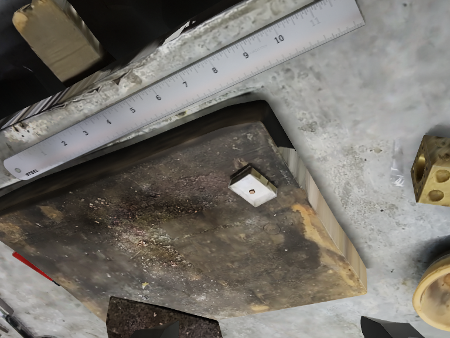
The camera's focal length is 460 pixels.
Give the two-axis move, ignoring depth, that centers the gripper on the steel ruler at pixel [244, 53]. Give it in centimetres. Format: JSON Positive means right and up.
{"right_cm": -1.4, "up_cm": 15.3}
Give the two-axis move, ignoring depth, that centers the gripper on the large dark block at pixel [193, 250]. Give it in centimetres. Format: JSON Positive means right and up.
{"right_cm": -6.2, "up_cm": 0.5}
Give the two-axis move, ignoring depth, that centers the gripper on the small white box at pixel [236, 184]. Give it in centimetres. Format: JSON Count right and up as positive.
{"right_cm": -2.1, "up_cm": 6.6}
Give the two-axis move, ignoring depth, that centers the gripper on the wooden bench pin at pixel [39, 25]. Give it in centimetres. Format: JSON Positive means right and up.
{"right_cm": -16.9, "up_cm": 18.5}
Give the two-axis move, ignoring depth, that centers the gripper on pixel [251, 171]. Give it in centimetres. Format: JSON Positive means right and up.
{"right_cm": -1.0, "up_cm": 7.5}
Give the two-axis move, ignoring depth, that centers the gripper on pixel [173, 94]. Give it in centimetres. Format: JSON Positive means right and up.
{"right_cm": -6.6, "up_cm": 13.1}
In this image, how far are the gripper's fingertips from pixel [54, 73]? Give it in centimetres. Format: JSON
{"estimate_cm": 27.0}
